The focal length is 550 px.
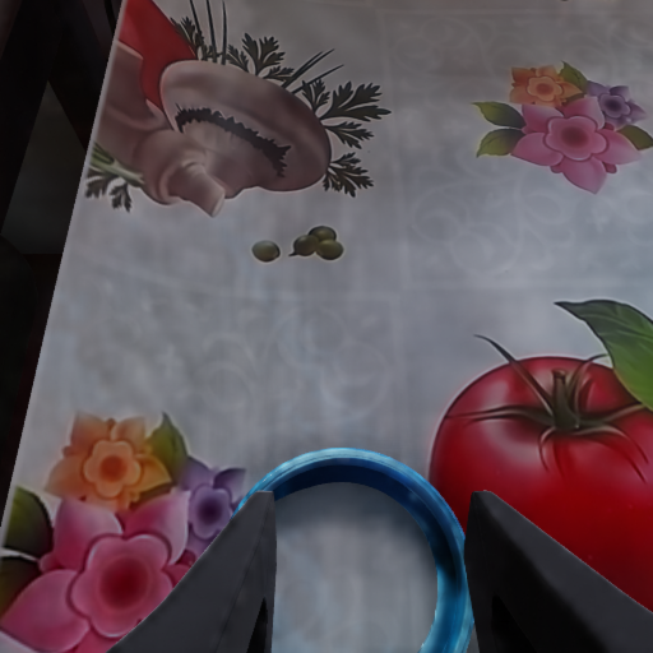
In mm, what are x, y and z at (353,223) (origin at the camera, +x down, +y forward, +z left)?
(-32, 170, -8)

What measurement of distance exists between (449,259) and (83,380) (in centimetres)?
10.5

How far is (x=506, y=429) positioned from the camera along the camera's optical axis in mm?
141

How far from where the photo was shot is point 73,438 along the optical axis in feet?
0.404

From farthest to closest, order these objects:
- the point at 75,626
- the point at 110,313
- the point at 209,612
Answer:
the point at 110,313, the point at 75,626, the point at 209,612

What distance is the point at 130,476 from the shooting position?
0.127 m

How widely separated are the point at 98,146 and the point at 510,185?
12.3 centimetres

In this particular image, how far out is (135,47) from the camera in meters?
0.167

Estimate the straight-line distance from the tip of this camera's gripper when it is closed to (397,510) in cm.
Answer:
4.7

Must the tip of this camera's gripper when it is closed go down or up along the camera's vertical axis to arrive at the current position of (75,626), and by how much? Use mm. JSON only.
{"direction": "down", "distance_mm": 29}

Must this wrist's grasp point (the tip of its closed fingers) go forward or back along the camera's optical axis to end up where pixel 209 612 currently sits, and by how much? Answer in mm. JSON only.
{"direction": "back", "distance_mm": 37}

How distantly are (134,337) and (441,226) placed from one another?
0.313 feet

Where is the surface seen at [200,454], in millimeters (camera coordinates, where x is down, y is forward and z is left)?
(31, 135, 31)

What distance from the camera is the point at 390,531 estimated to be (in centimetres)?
13.1

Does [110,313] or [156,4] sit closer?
[110,313]

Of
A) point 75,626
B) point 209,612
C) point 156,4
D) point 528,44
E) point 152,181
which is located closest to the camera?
point 209,612

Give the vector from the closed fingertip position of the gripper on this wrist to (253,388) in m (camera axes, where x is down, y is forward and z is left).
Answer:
(-0.015, 0.056, 0.026)

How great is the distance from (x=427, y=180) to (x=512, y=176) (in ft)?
0.090

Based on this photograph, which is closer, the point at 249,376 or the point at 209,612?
the point at 209,612

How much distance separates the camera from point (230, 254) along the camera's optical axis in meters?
0.161

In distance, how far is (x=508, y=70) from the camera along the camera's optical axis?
20.3cm

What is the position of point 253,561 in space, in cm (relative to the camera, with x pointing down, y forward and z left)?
(2.7, 6.4, 0.8)

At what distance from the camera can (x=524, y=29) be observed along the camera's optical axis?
214mm

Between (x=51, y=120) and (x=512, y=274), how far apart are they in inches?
17.23

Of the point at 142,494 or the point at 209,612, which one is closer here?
the point at 209,612

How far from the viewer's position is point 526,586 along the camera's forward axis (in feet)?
0.209

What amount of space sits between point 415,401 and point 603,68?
0.494 ft
